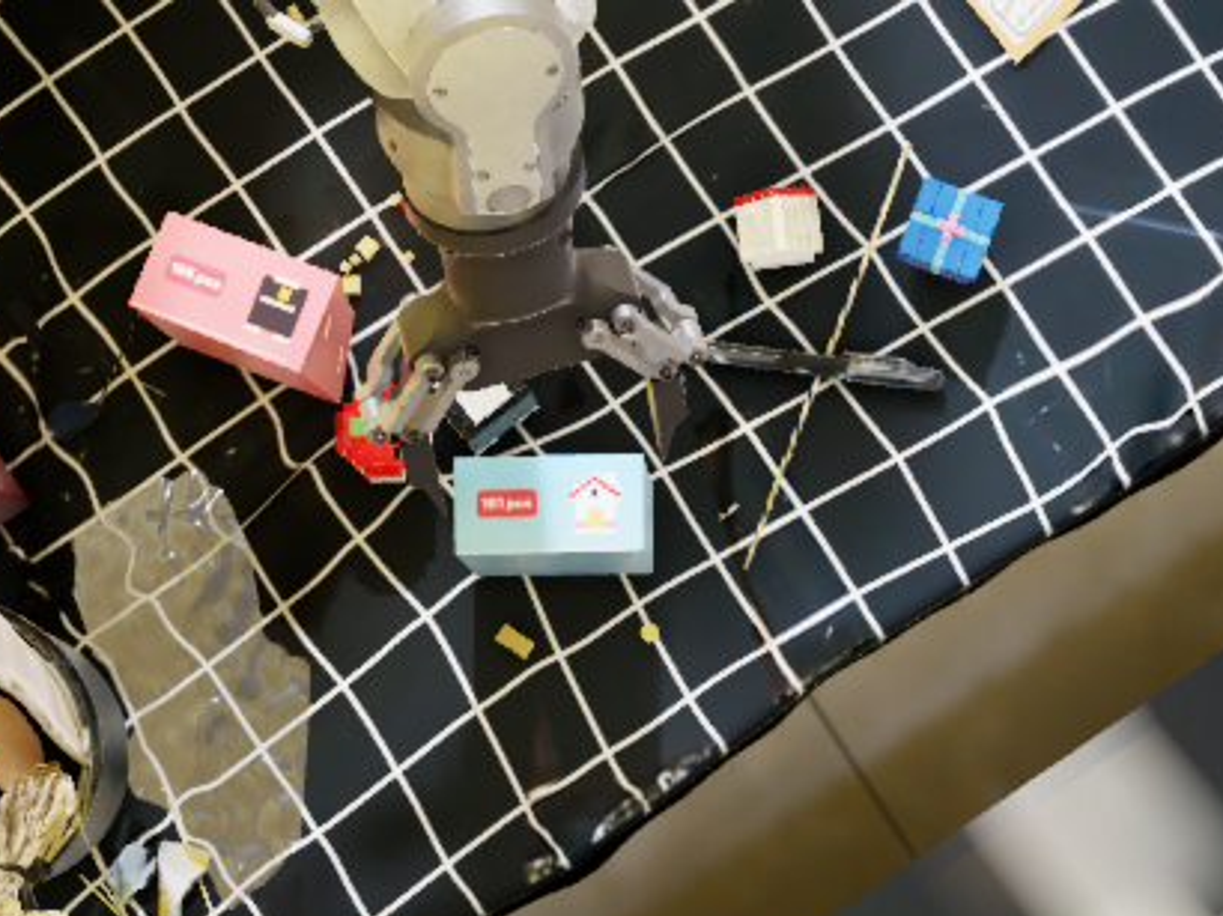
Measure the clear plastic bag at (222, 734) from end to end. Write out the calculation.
True size ≈ 17.9 cm
Edge pixels: (147, 486), (266, 879)
Apparent size = √((266 - 147)² + (879 - 486)²) = 411 px
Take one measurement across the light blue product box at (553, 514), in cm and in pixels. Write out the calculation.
True size ≈ 8.6 cm
Edge pixels: (454, 514), (652, 514)
Apparent size = 652 - 454 = 198 px
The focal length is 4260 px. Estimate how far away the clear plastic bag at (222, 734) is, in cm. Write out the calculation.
Depth = focal length · true size / apparent size = 4260 · 17.9 / 411 = 185.5 cm
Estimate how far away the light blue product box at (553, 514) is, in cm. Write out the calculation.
Depth = focal length · true size / apparent size = 4260 · 8.6 / 198 = 185.0 cm
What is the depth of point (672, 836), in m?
2.584
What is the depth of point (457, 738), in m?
1.855
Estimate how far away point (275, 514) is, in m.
1.867
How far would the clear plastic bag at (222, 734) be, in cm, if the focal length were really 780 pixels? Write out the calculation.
Depth = focal length · true size / apparent size = 780 · 17.9 / 411 = 34.0 cm
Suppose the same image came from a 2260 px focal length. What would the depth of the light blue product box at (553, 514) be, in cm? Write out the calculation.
Depth = focal length · true size / apparent size = 2260 · 8.6 / 198 = 98.2 cm
